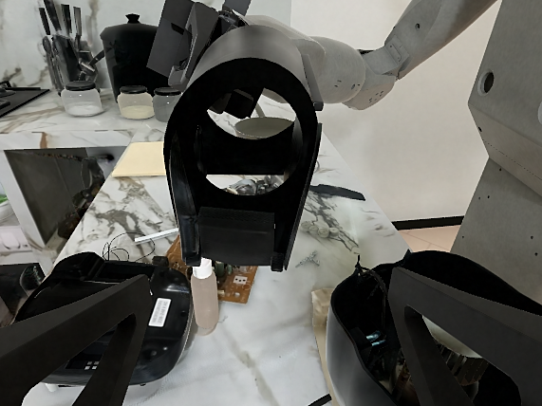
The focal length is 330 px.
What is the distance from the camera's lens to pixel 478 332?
0.072 m

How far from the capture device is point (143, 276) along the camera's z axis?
116 mm

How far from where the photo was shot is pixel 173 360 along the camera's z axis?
0.349 metres

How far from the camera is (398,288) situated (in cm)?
11.3

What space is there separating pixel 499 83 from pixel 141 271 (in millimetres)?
512

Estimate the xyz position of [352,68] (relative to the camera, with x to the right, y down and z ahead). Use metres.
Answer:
(0.137, -0.226, 0.569)

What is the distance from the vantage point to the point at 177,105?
0.542 feet

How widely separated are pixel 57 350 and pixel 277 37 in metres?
0.200

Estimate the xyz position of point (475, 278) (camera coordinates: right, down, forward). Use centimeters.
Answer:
(21.1, 7.9, 33.9)

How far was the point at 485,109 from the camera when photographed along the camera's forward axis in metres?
0.424

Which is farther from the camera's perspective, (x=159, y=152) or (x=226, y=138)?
(x=159, y=152)

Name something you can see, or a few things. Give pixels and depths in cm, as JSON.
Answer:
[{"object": "pinkish-beige spray bottle", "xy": [201, 286], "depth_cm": 39.2}, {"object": "pale yellow rectangular sheet", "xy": [140, 162], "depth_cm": 86.6}, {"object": "knife stand", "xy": [72, 69], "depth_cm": 142.0}]

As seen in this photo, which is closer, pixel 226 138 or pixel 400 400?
pixel 226 138

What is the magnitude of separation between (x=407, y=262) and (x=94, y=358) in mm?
361

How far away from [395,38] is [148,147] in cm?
68.8

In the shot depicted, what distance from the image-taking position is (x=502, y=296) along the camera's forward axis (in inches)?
12.57

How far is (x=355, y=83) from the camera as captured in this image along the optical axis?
0.592 metres

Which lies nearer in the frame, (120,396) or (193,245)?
(120,396)
